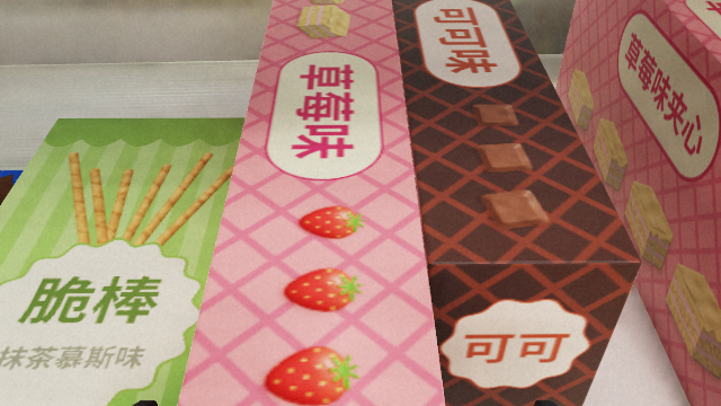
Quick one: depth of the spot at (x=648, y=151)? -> 21.7 cm
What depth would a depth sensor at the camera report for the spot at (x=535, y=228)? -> 12.1 cm
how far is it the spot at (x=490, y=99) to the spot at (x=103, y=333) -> 11.2 cm
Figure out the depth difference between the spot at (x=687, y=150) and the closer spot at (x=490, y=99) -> 3.3 cm
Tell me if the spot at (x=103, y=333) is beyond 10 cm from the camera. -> Yes
